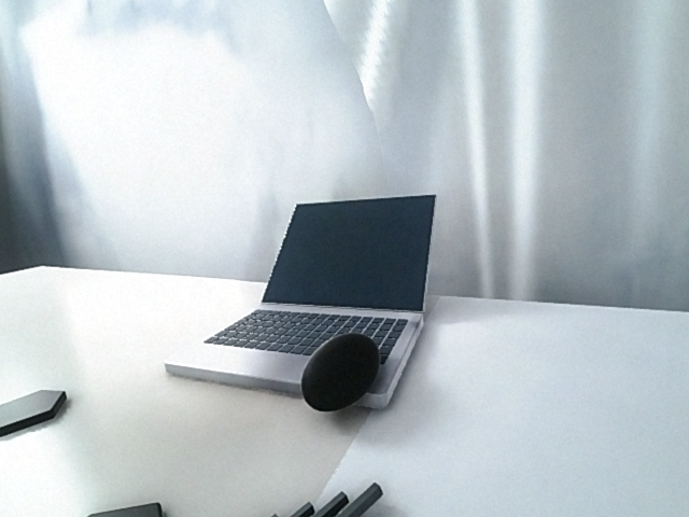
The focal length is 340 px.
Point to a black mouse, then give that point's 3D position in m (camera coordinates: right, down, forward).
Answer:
[345,372], at (0.000, 0.088, 0.267)

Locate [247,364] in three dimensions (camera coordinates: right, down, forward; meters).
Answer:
(-0.098, 0.105, 0.341)

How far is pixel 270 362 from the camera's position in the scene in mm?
341

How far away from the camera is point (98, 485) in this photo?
228 mm

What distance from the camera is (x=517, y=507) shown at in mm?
190

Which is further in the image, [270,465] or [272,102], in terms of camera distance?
[272,102]

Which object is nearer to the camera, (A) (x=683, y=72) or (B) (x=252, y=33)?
(A) (x=683, y=72)

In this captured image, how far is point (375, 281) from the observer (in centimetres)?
47.7

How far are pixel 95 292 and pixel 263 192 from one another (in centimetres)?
60.6

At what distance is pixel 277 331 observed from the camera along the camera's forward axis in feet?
1.361

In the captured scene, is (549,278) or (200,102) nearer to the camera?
(549,278)

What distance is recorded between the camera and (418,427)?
0.842 feet

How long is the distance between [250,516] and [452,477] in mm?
123

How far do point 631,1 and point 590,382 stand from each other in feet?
1.683

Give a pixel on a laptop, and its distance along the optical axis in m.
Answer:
(320, 279), 0.509 m

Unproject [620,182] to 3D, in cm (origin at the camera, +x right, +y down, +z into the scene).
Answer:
(40.9, -11.4, 51.5)

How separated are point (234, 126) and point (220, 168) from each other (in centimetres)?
16.5

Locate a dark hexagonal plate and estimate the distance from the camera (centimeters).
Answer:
(6, 423), 28.7 centimeters

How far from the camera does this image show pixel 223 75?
115.5 cm

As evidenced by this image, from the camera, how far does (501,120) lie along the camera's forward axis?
572mm
